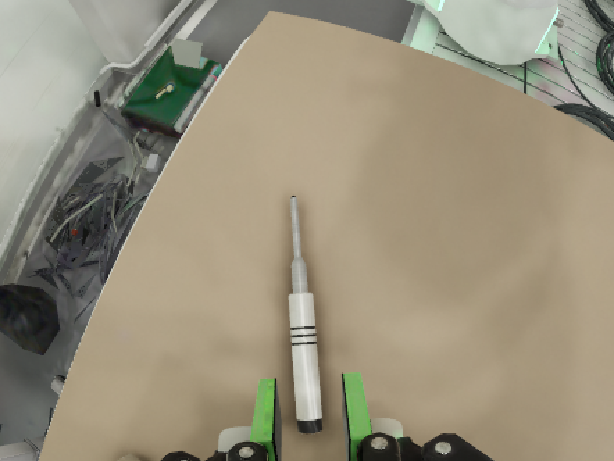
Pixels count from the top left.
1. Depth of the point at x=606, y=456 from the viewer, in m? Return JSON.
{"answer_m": 0.172}
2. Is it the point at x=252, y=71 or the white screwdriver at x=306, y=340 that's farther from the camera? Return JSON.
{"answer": "point at x=252, y=71"}
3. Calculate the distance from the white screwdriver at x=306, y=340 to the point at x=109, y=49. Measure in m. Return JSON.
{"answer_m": 1.500}
